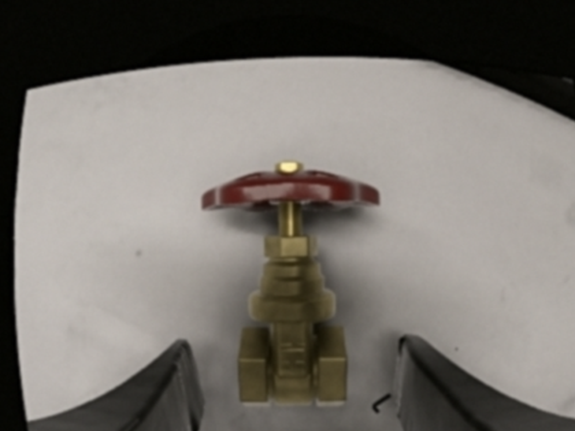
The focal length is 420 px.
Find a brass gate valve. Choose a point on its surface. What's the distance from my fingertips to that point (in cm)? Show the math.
Where the fingertips would meet: at (301, 366), depth ≈ 12.7 cm
Brass gate valve: at (289, 301), depth ≈ 11.3 cm
Ahead = object depth - fingertip depth = 11.3 - 12.7 = -1.4 cm
Right of the fingertips ≈ -0.4 cm
Down from the fingertips ≈ -2.2 cm
Straight-line distance = √(ahead² + right² + down²) = √((-1.4)² + (-0.4)² + (-2.2)²) = 2.6 cm
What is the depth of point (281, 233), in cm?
12.3
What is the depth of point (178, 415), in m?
0.101
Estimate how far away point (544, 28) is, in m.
0.015
